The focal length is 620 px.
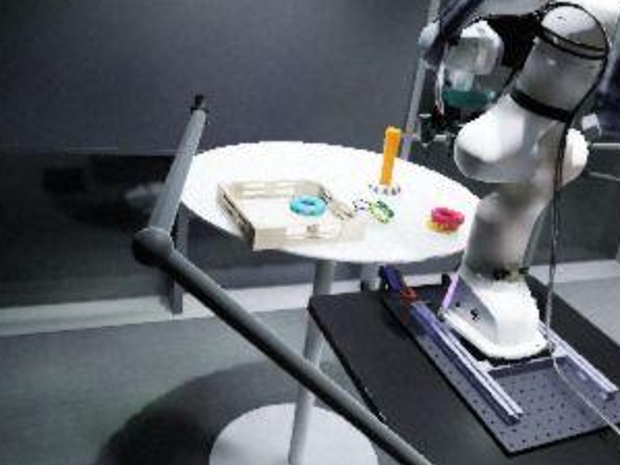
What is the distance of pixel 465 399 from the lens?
40.39 inches

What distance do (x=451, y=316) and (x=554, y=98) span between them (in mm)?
449

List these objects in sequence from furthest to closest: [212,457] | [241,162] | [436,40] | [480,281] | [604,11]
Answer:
[212,457] → [241,162] → [436,40] → [480,281] → [604,11]

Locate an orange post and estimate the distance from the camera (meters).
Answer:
(378, 185), 1.832 meters

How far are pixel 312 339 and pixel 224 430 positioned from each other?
61.1cm

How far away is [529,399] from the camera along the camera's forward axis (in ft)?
3.42

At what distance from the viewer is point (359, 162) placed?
2.11 m

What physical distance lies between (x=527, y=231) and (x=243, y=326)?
650mm

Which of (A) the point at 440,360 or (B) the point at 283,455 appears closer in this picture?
(A) the point at 440,360

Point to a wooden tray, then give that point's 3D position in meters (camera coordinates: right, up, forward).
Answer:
[262, 212], at (-0.119, 0.050, 1.606)

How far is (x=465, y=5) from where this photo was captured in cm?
114.8

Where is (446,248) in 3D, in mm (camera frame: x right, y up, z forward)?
(345, -39, 1540)

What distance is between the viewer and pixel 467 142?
39.63 inches

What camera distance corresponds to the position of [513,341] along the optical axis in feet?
3.56

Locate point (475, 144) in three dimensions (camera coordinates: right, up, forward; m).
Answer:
(0.272, 0.145, 0.995)

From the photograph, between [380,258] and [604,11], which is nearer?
[604,11]

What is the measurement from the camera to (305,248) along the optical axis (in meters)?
1.45

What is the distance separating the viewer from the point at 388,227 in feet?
5.32

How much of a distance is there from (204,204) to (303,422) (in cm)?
92.6
